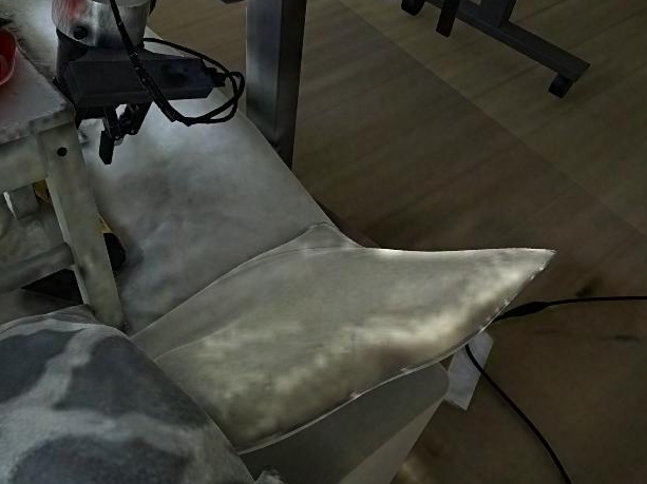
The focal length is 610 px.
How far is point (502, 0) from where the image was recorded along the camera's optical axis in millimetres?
1718

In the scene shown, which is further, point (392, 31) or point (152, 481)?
point (392, 31)

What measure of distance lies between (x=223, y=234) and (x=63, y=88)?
23.2 cm

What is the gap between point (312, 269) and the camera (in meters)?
0.56

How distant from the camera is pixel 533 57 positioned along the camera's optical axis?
1.75m

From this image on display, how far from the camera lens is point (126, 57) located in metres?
0.59

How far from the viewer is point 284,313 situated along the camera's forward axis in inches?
19.24

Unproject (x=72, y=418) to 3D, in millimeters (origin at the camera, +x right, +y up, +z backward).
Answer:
(-140, -98, -341)

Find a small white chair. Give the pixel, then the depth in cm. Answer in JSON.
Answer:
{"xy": [21, 135], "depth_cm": 47.6}

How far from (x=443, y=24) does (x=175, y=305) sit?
18.73 inches

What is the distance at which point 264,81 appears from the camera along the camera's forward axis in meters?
1.08

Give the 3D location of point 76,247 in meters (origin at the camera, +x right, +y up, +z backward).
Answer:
(-0.233, -0.005, -0.577)

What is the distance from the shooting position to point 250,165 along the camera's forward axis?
815 mm

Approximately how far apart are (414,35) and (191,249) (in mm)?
1429

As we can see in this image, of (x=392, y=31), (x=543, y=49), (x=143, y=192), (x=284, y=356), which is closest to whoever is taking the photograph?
(x=284, y=356)

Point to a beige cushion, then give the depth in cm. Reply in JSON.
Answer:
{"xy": [318, 343], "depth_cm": 43.2}

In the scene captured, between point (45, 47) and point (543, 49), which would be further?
point (543, 49)

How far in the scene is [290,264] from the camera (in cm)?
61.4

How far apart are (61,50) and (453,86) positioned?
1.35 m
